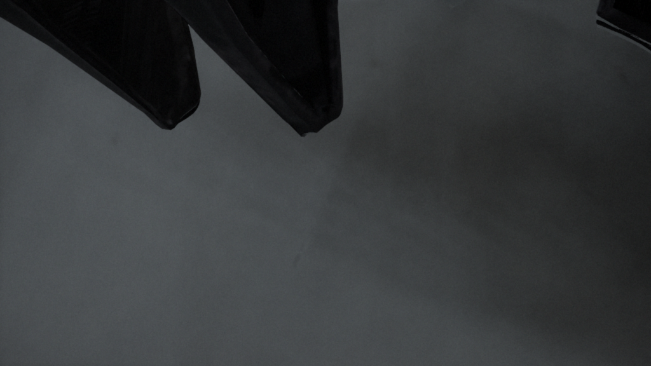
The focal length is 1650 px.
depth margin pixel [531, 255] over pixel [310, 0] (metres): 0.14
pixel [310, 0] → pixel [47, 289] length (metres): 0.18
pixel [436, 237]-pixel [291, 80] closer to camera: pixel [291, 80]
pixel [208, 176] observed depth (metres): 0.51
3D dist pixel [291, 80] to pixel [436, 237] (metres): 0.15
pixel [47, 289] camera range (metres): 0.50
